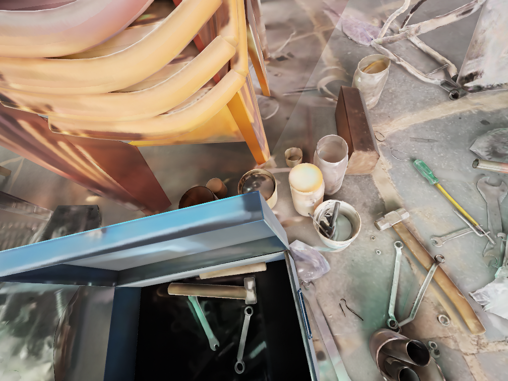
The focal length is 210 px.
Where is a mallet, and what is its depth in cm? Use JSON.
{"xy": [247, 295], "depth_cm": 53.5}
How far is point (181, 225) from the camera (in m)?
0.294
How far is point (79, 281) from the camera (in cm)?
47.3
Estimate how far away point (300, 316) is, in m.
0.436
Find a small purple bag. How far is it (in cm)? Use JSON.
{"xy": [303, 256], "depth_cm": 62.7}
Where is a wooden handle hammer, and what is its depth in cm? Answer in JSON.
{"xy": [401, 215], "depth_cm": 60.3}
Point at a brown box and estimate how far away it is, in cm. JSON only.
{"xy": [351, 119], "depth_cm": 65.2}
